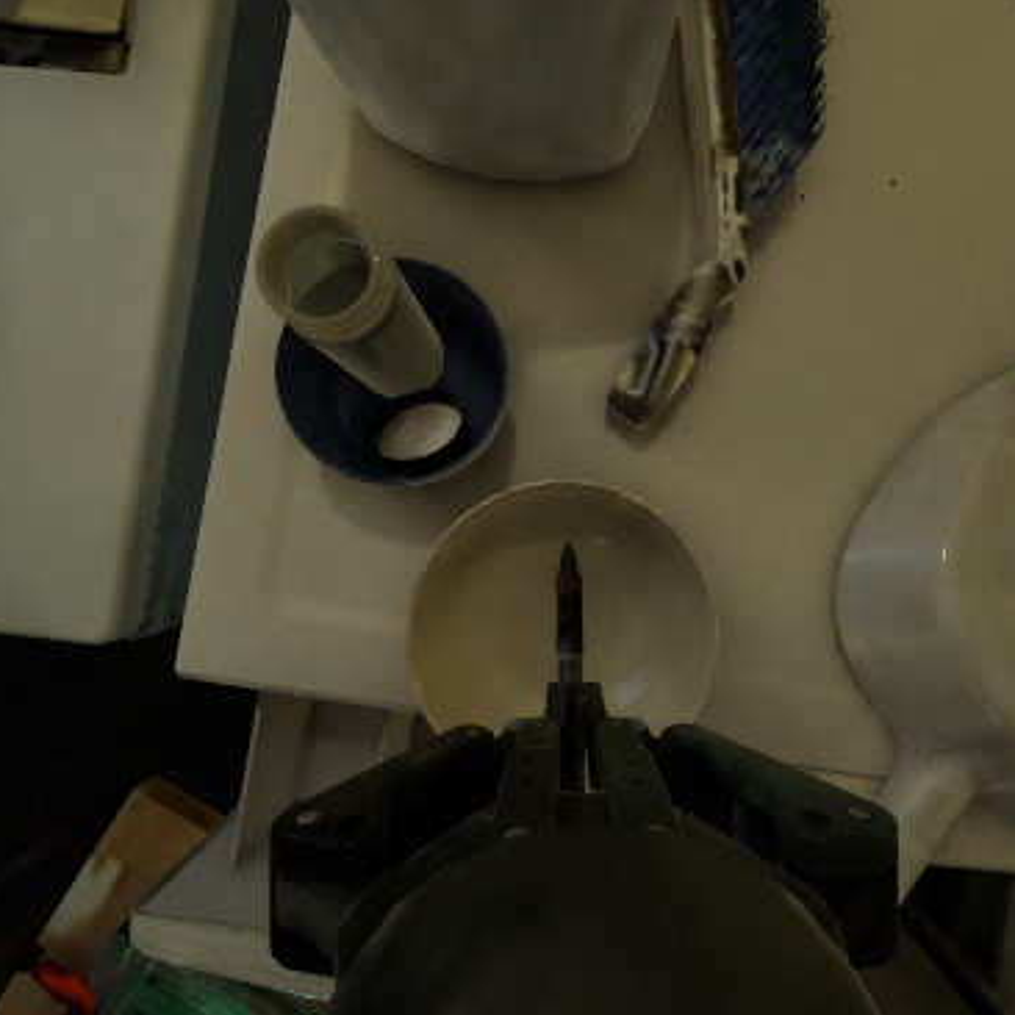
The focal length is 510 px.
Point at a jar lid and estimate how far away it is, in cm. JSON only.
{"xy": [420, 439], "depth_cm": 26.5}
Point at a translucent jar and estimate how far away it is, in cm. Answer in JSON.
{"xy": [400, 350], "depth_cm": 22.2}
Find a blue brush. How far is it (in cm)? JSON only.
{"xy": [730, 109], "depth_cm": 26.3}
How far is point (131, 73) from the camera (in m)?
0.362
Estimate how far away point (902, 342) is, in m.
0.297
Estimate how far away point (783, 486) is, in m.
0.294
